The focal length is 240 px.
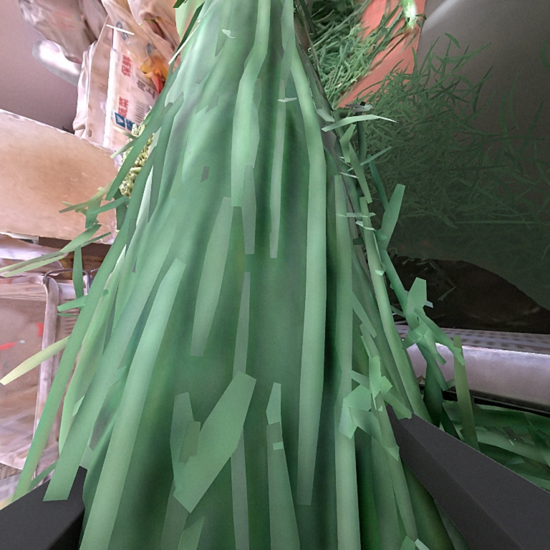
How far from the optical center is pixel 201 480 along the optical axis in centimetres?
4.1

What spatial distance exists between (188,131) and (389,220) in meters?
0.085

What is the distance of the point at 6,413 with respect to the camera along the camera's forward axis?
0.777 metres

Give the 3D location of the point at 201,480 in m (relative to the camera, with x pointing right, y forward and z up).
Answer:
(-0.013, 0.041, -0.036)

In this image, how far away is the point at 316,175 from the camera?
0.238 feet

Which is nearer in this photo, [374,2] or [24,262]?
[24,262]

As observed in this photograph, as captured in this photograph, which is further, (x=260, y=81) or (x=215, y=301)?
(x=260, y=81)

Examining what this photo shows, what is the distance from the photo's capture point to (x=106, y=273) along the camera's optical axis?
7.6cm

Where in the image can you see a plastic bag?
(150, 61)

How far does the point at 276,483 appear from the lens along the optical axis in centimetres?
4.3

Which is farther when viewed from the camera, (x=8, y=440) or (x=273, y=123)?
(x=8, y=440)

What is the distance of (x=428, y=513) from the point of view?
6.6 centimetres

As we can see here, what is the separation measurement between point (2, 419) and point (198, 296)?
117.6 cm

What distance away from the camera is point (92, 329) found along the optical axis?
0.264 feet

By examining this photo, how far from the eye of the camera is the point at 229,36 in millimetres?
93

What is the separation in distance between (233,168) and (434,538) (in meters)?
0.113

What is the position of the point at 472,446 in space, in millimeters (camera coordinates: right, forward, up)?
(67, 80, -58)

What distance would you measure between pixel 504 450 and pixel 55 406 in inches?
6.98
